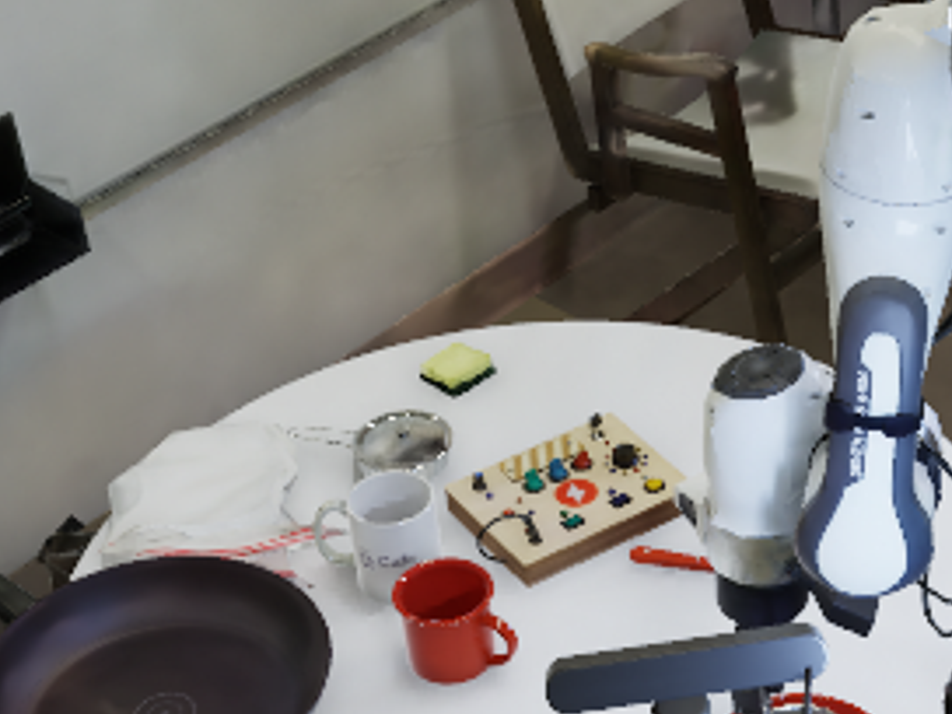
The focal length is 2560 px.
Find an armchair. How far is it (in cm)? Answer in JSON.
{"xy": [743, 169], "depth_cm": 340.8}
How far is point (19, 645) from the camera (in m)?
2.309
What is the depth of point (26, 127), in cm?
313.4
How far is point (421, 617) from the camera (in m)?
2.340
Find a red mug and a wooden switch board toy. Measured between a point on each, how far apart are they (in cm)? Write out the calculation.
Red mug: at (439, 610), depth ≈ 234.7 cm
Wooden switch board toy: at (589, 488), depth ≈ 247.0 cm
Gap across the image ≈ 17.6 cm
Depth gap = 247.0 − 234.7 = 12.3 cm
Total distance = √(gap across the image² + depth gap²) = √(17.6² + 12.3²) = 21.5 cm
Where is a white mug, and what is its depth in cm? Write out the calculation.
Pixel: (376, 519)
Opposite edges: (345, 566), (428, 483)
Apparent span = √((428 − 345)² + (566 − 483)²) = 117 px
Actual span ≈ 11.3 cm
Depth = focal length × actual span / apparent span = 2560 × 11.3 / 117 = 247.2 cm
